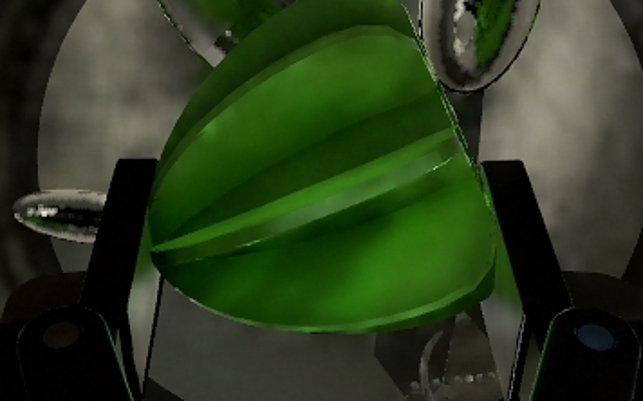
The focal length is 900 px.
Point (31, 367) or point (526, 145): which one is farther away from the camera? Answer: Point (526, 145).
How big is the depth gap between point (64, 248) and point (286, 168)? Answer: Approx. 62 mm.
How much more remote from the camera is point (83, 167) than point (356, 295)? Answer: Approx. 59 mm.
